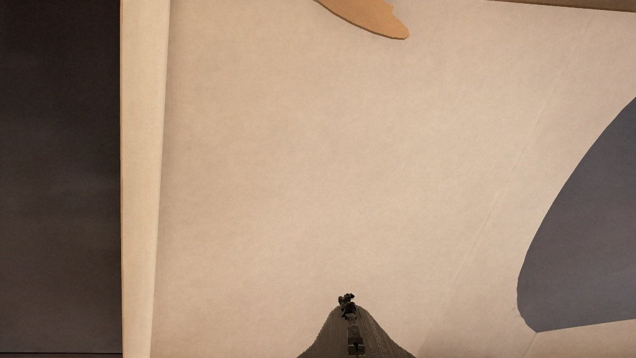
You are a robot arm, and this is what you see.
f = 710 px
I can touch pixel 417,120 with my fingertips by moving 1.9 cm right, 4.0 cm up and 3.6 cm forward.
Counting only the direction the gripper points, pixel 419,229 is ahead of the jaw tips by 5.2 cm.
Measured sideways from the fingers, the position of pixel 630,336 is 12.6 cm right.
To bring the tool in line with pixel 419,229, nudge it right.
In the gripper frame, the vertical correction needed to align with pixel 630,336 is 8.3 cm down.
The forward distance from the fingertips along the gripper's axis to pixel 630,336 is 10.1 cm.
